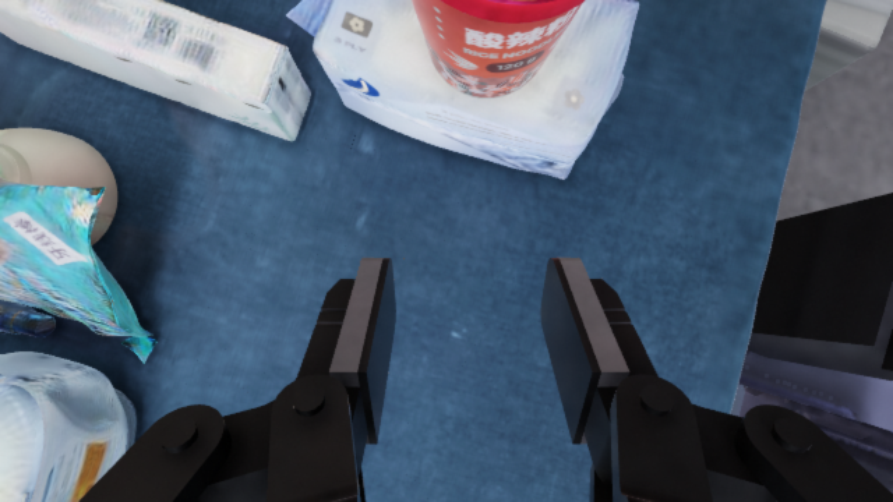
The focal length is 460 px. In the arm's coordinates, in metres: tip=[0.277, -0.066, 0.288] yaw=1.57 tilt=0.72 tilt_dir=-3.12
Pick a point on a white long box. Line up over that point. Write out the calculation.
White long box: at (271, 88)
Where the gripper would land: (459, 299)
Offset right in the image: about -0.133 m
Offset up in the image: about 0.148 m
Image right, in the arm's axes = (cos(yaw), sin(yaw)) = (cos(1.57), sin(1.57)) = (0.001, 1.000)
Image up, in the arm's axes = (-sin(yaw), cos(yaw)) = (-1.000, 0.001)
Move = offset right * image right + offset up * image up = -0.133 * (0.001, 1.000) + 0.148 * (-1.000, 0.001) = (-0.148, -0.133) m
Target = tip + move = (0.277, -0.066) + (-0.148, -0.133) = (0.129, -0.199) m
Length of the move = sqrt((-0.148)^2 + (-0.133)^2) = 0.199 m
Lined up before moving (within 0.02 m)? 0.199 >= 0.02, so no
